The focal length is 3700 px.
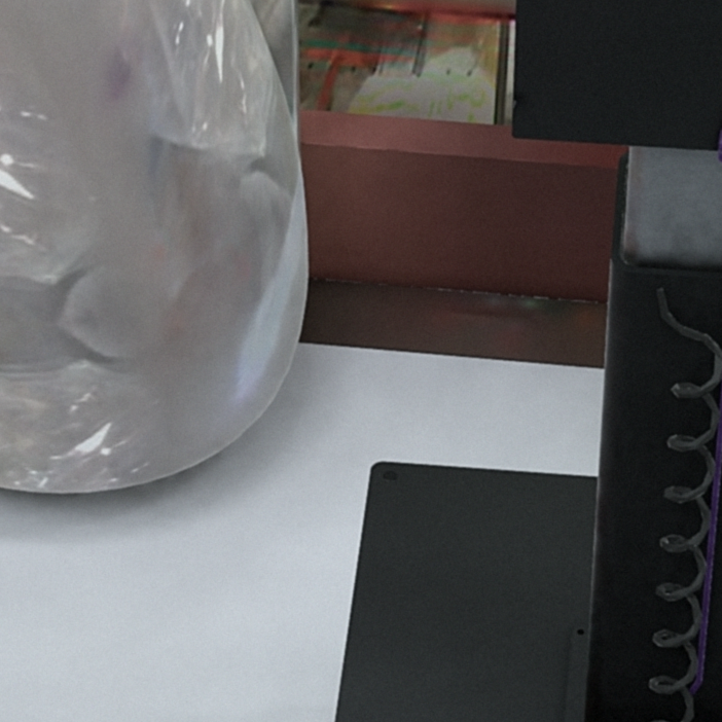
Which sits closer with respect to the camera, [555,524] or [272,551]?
[555,524]

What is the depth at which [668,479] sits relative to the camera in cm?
288.2

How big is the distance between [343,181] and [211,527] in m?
0.42

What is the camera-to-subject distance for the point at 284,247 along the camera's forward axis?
3.69 m

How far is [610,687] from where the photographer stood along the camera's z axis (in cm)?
305.6

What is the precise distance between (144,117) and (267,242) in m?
0.24

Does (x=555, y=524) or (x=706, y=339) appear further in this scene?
(x=555, y=524)

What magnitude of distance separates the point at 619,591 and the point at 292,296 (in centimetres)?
85.7

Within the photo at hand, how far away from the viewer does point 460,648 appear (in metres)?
3.24

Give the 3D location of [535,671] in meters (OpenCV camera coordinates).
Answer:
(0.151, 0.269, 3.219)

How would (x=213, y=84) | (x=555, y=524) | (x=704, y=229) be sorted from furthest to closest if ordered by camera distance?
(x=213, y=84), (x=555, y=524), (x=704, y=229)

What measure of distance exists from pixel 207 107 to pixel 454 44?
0.47m

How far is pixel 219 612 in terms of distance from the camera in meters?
3.71

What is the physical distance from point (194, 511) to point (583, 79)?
1.32 meters

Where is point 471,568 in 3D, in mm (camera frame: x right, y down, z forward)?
(99, 185, 3308)

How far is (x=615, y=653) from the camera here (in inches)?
119.18

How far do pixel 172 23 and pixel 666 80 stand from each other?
3.248 ft

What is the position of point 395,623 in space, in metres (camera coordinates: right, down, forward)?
(0.030, 0.231, 3.260)

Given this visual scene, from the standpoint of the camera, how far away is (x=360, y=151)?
3.93m

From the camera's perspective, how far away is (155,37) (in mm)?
3466

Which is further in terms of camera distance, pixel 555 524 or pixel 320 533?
pixel 320 533

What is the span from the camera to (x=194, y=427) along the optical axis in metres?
3.72

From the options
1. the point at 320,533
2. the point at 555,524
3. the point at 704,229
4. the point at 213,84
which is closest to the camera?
the point at 704,229
